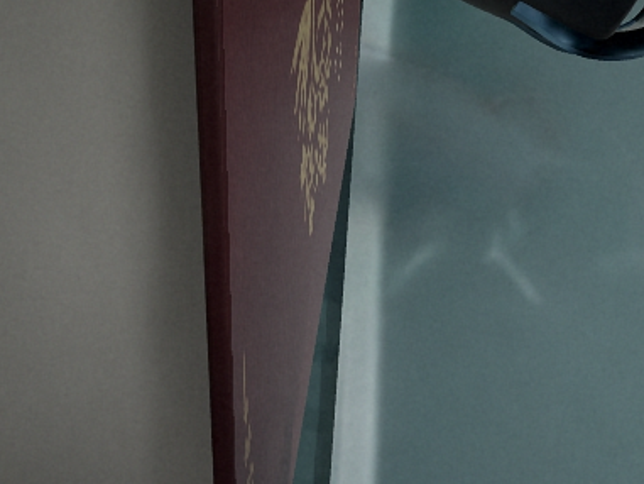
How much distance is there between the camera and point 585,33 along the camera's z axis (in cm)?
80.5

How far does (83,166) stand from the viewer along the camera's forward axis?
7.4cm

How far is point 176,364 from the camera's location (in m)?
0.083

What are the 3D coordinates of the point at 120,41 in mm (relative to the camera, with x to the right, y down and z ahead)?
(-15, -15, 68)

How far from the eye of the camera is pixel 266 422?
0.345 feet

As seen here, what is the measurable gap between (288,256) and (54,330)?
1.58 inches

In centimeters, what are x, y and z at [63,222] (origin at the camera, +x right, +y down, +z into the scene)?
(-2.2, -0.2, 7.7)

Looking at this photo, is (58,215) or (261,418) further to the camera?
(261,418)

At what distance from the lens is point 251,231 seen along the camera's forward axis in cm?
8.2

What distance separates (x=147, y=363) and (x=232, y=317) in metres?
0.013

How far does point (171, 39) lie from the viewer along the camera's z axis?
0.068 metres

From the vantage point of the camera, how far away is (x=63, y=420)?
0.088 meters

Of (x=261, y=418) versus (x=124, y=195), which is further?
(x=261, y=418)

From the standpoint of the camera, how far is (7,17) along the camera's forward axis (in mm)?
68

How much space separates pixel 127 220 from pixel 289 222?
4.2 centimetres

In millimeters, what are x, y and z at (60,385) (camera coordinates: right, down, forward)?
(-25, 13, 86)

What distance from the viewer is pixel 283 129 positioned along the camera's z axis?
0.102 metres

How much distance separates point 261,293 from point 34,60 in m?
0.034
